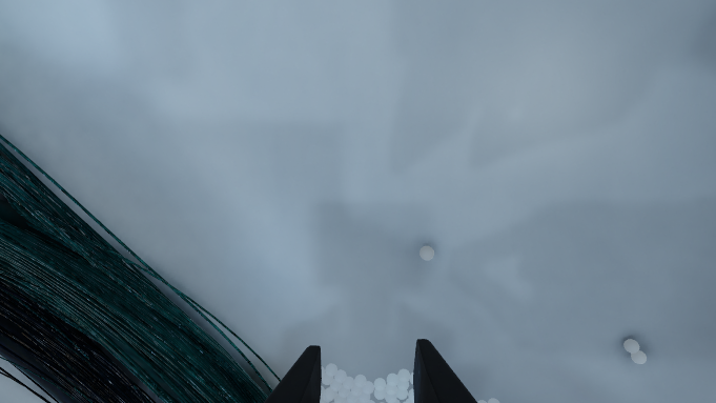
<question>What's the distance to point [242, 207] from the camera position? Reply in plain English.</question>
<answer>I'd say 15.7 cm.</answer>
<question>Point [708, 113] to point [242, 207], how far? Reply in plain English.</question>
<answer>It comes to 16.7 cm.</answer>
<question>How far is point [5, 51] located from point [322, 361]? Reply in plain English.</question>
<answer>That's roughly 16.7 cm.</answer>
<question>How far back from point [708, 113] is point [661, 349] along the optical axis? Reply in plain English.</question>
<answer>By about 3.9 cm.</answer>
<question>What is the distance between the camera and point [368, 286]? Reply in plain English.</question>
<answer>Point [368, 286] sits about 16.9 cm away.</answer>
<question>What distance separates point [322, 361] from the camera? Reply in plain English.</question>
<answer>It's roughly 18.6 cm from the lens.</answer>
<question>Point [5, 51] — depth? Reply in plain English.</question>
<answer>Roughly 13.9 cm from the viewpoint.</answer>
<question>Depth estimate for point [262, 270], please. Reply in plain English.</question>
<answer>About 16.8 cm.</answer>
